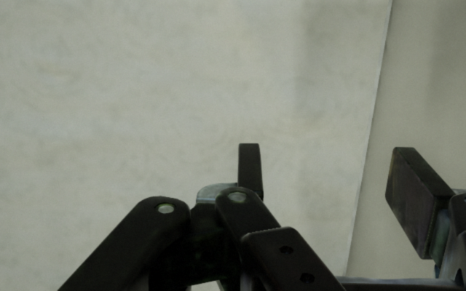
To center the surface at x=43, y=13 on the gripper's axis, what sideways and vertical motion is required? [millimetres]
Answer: left 108 millimeters, then up 50 millimeters
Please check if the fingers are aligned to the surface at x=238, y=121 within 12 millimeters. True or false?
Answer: false
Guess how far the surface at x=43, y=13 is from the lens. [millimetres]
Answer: 185 millimeters
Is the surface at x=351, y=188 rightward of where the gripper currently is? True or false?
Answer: true
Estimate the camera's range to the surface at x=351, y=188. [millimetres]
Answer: 214 millimeters
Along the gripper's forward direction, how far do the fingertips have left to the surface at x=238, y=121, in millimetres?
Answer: 37 millimeters
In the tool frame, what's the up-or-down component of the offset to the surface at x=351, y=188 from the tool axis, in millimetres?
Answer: down 29 millimeters
